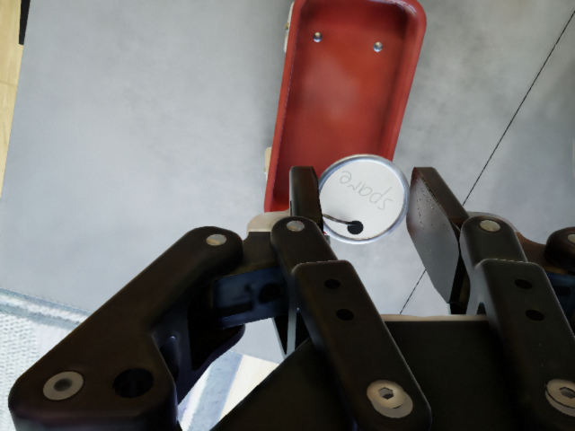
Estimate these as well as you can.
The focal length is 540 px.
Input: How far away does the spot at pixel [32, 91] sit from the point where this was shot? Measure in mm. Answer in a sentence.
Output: From the viewpoint of this photo, the spot at pixel [32, 91] is 247mm away.
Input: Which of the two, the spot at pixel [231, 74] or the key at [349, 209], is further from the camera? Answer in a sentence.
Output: Between the spot at pixel [231, 74] and the key at [349, 209], the greater distance from the camera belongs to the spot at pixel [231, 74].
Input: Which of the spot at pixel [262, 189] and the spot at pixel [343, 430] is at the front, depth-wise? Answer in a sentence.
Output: Of the spot at pixel [262, 189] and the spot at pixel [343, 430], nearest the camera position is the spot at pixel [343, 430].
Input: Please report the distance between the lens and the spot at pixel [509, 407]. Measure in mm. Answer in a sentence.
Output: The estimated depth of the spot at pixel [509, 407] from the camera is 81mm.
